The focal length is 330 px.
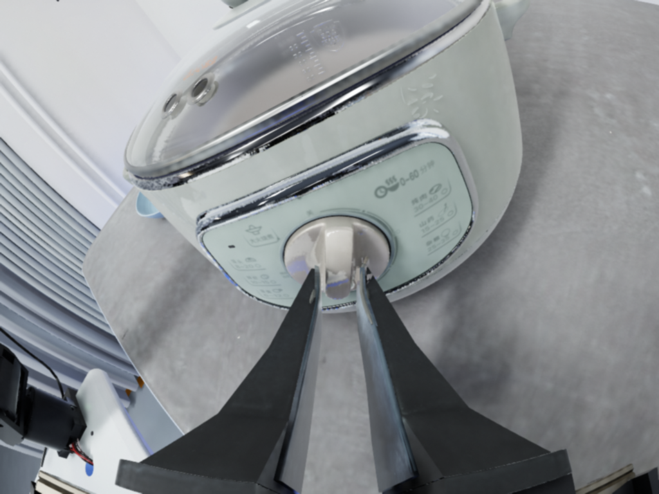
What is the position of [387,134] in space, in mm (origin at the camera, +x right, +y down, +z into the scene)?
(18, -35, 97)

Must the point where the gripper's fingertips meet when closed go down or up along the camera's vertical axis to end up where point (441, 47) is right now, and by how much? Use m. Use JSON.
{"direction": "up", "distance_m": 0.073}

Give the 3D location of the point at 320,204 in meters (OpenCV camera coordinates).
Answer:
(-0.003, -0.014, 0.106)

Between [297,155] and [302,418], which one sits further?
[297,155]

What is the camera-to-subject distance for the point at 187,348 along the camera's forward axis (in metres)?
0.249

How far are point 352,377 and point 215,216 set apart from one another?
121 millimetres

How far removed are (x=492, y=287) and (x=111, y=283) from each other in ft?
1.479

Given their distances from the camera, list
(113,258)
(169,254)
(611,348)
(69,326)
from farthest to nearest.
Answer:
1. (69,326)
2. (113,258)
3. (169,254)
4. (611,348)

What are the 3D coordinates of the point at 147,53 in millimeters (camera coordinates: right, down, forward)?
(-706, -748, 972)

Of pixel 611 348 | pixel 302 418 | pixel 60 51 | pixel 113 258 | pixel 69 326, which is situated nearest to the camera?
pixel 302 418

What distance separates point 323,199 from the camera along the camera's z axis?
0.105 m

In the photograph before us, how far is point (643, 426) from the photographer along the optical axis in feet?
0.290

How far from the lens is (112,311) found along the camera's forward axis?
34.1 centimetres

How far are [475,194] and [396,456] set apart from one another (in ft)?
0.320

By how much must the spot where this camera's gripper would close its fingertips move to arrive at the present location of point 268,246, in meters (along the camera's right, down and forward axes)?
(-0.026, -0.010, 0.009)

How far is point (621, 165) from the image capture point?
0.164 meters

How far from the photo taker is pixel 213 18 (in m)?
0.820

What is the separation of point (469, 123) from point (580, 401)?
142 millimetres

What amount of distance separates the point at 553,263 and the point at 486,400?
87mm

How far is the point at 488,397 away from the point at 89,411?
37.5cm

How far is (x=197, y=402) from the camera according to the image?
8.41 inches

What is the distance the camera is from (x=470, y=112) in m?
0.106

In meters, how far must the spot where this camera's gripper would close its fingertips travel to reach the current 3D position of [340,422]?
0.104

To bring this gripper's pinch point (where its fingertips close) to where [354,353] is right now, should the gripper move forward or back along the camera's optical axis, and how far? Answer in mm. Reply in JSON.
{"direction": "forward", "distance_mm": 75}

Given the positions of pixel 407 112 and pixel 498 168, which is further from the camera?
pixel 498 168

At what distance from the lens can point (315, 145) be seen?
95 mm

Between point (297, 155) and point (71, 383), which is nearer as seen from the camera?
point (297, 155)
